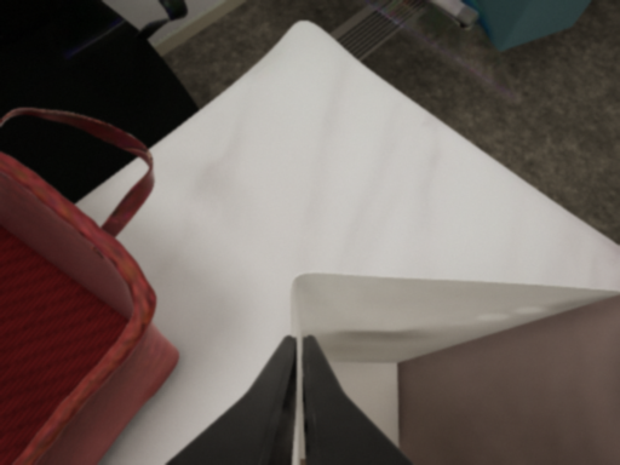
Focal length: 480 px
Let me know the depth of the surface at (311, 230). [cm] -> around 50.7cm
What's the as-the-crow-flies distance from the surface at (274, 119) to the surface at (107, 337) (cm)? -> around 29.5cm
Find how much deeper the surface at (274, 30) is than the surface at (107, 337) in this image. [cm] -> around 111.9cm
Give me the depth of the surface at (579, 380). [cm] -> around 14.4cm
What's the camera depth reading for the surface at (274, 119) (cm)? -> around 55.8cm
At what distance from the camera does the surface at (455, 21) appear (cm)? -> around 165.2cm
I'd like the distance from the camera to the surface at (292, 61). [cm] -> around 59.4cm
